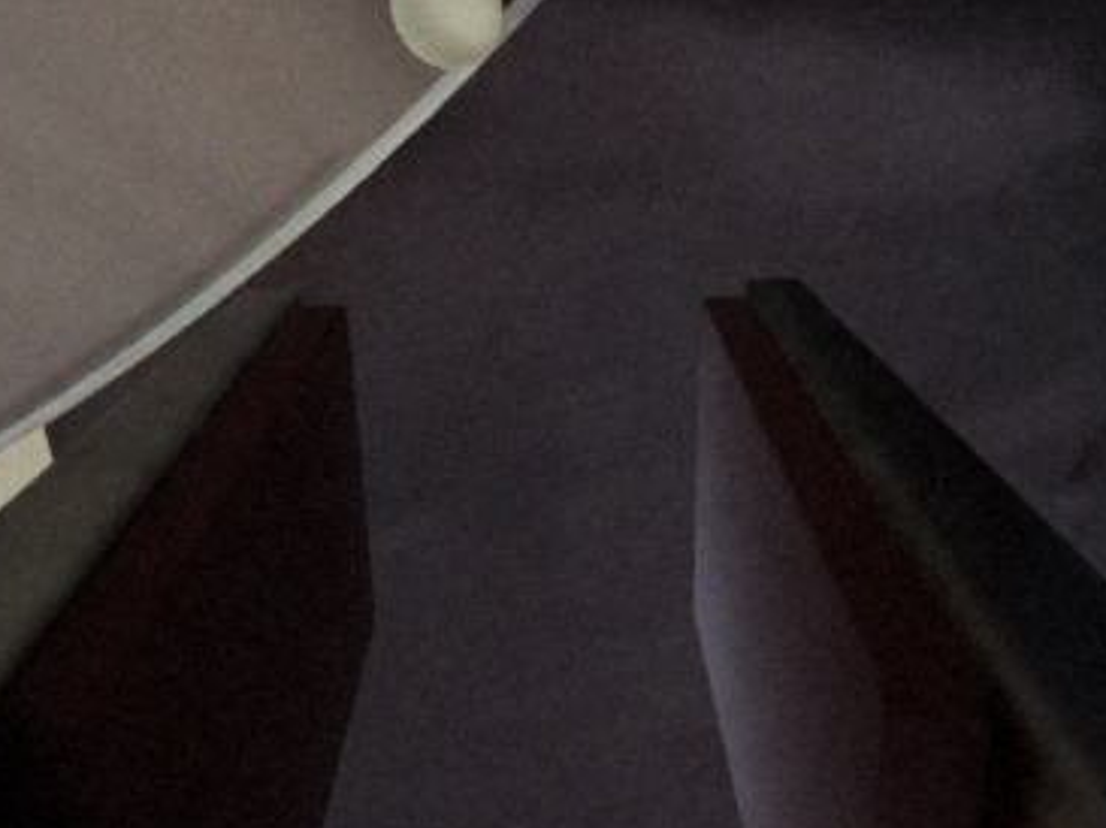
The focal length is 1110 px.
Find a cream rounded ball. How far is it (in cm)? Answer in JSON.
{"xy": [448, 31], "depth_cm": 11.1}
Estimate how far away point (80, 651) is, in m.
0.034
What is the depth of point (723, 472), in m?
0.062
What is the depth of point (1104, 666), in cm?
3.1
